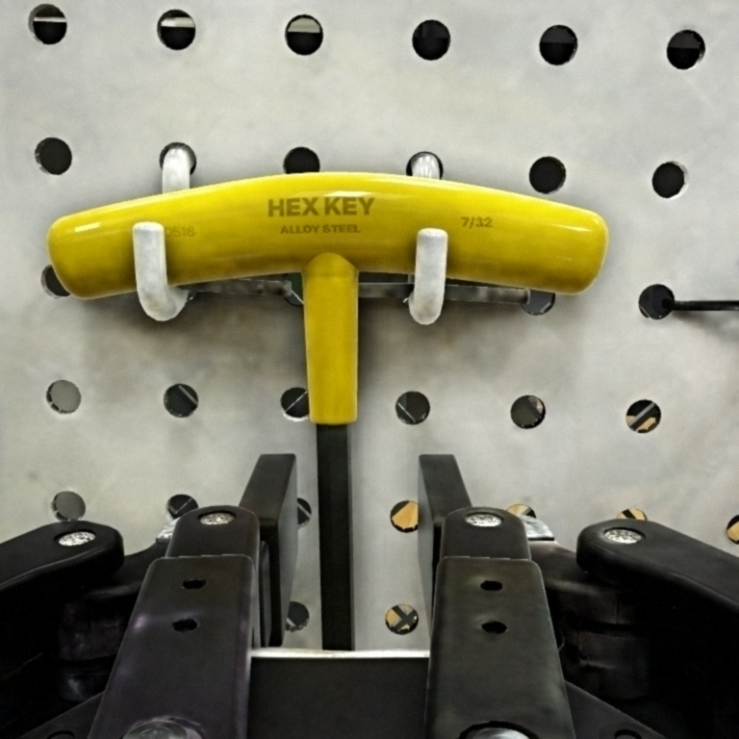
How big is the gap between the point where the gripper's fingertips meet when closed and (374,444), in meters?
0.021

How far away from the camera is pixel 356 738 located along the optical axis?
7.3 centimetres

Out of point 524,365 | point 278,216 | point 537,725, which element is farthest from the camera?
point 524,365

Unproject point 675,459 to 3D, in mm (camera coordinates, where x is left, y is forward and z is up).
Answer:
(-68, 183, -20)

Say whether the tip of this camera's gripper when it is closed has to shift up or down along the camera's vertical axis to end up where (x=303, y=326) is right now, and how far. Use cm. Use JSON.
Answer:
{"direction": "up", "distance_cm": 3.5}

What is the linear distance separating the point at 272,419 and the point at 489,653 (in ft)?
0.369

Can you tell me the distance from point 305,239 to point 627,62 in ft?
0.246

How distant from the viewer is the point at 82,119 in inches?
6.58

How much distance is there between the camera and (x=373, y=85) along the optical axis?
0.546ft

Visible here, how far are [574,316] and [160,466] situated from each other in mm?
96

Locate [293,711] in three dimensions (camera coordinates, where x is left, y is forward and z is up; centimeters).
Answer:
(0.7, 7.7, -3.2)

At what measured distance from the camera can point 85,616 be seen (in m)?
0.110

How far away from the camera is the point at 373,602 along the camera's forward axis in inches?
7.50

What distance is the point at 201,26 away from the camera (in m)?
0.164

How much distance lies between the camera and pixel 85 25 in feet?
0.536

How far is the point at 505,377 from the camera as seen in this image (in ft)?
0.589

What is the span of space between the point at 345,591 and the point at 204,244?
0.075m

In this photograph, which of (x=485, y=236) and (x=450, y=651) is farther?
(x=485, y=236)

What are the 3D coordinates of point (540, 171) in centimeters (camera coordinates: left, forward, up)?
(-7.8, 37.7, 9.0)

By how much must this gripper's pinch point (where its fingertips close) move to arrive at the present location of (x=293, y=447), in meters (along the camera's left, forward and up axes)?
(0.014, 0.018, 0.009)

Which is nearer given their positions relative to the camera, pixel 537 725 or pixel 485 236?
pixel 537 725

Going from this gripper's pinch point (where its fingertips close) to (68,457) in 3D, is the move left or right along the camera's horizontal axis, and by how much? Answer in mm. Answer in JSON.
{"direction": "left", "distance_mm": 64}

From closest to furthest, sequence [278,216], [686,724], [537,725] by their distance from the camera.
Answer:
[537,725], [686,724], [278,216]

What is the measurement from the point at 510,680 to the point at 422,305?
89 millimetres

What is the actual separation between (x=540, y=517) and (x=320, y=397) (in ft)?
0.202

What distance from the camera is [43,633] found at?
0.381 ft

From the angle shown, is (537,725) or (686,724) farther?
(686,724)
